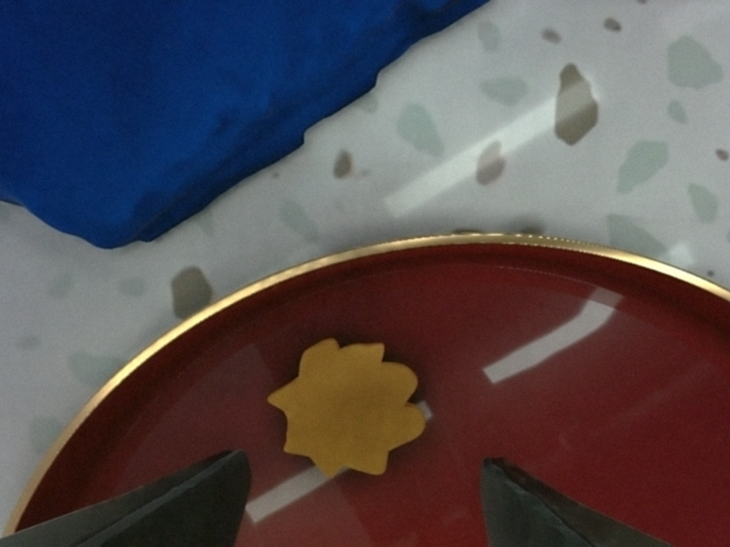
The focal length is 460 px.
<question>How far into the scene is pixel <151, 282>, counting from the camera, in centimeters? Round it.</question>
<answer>16 cm.</answer>
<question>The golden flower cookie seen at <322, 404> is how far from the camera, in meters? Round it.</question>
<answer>0.14 m.</answer>
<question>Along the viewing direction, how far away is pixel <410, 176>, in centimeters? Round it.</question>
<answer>15 cm.</answer>
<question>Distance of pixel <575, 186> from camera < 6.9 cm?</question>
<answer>No.</answer>
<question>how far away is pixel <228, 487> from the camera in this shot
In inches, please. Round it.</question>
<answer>4 in.</answer>
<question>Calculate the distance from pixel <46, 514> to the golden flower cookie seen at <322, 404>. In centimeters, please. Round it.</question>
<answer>9 cm.</answer>
